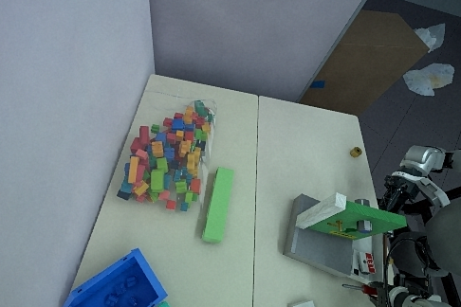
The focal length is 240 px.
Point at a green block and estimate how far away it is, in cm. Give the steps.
Location: (212, 232)
Endpoints: (211, 242), (226, 168)
Size in pixels = sqrt((226 - 211)**2 + (242 - 168)**2) = 76 px
Actual size ~ 18.7 cm
Depth = focal length * actual size / size in pixels = 240 * 18.7 / 76 = 59.1 cm
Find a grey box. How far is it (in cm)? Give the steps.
Location: (316, 240)
Endpoints: (290, 218), (386, 252)
Size in pixels = sqrt((386 - 290)**2 + (252 - 218)**2) = 102 px
Actual size ~ 26.2 cm
Depth = focal length * actual size / size in pixels = 240 * 26.2 / 102 = 61.6 cm
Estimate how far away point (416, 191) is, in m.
0.576
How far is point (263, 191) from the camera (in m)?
0.685
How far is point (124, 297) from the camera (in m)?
0.501
